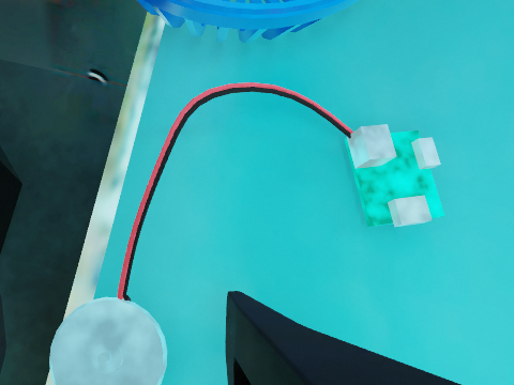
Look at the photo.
Input: Do we move right or left to line up with the spot at (255, 19)?
Output: Right
Input: Homework: in the wrist camera image, how far above or below the gripper axis is the spot at (255, 19)? Roughly is fine.
Output: 6 cm up
Input: How deep is the spot at (255, 19) relative to the fingertips, in the gripper's pointing direction? Roughly is fine.
Output: ~2 cm
